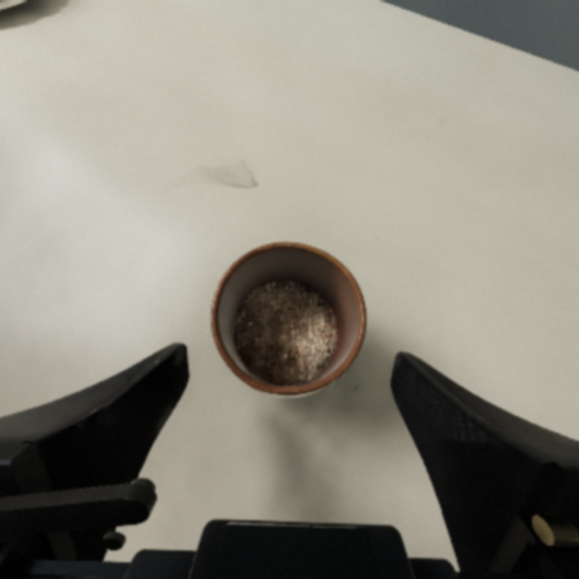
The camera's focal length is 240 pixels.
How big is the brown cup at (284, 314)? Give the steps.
True span: about 6.5 cm
Opposite edges: (233, 263), (343, 373)
Span in the image = sqrt((343 - 233)^2 + (373 - 263)^2) = 156 px
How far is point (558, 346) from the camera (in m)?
0.19
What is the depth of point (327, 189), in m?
0.22
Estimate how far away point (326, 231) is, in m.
0.21
